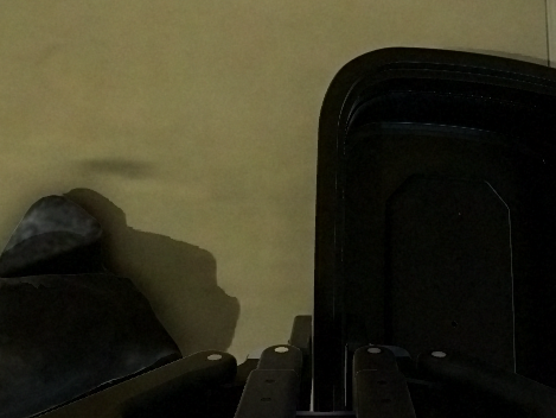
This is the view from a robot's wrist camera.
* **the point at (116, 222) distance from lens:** 0.250 metres.
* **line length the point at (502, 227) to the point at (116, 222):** 0.187 metres.
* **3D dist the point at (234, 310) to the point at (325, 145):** 0.109 metres.
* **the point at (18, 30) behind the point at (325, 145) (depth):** 0.071 metres.
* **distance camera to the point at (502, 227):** 0.236 metres.
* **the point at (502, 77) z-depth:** 0.208 metres.
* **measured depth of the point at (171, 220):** 0.254 metres.
